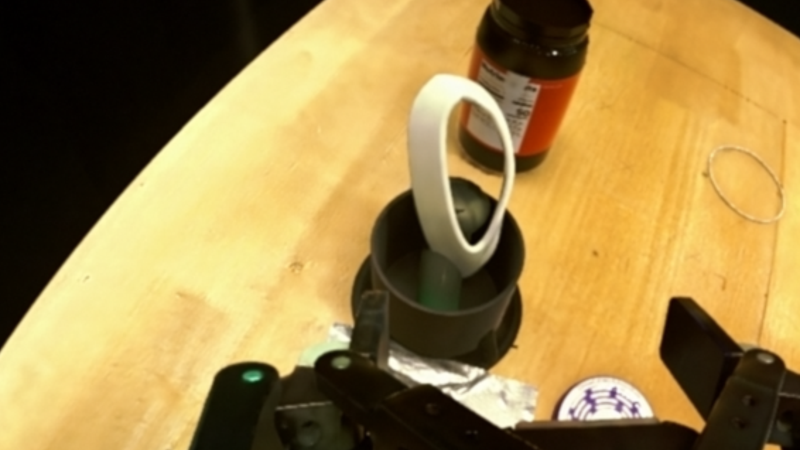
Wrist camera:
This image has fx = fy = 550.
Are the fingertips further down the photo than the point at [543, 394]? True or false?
false
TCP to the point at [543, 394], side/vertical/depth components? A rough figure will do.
right 4 centimetres; down 11 centimetres; forward 11 centimetres
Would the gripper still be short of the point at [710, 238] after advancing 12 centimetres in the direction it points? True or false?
true
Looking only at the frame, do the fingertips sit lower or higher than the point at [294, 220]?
lower
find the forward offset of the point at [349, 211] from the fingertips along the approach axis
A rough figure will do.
20 centimetres
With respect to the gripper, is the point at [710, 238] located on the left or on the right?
right
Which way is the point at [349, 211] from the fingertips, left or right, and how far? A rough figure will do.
left 8 centimetres
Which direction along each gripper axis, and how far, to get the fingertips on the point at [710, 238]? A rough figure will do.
right 19 centimetres; down 4 centimetres; forward 21 centimetres
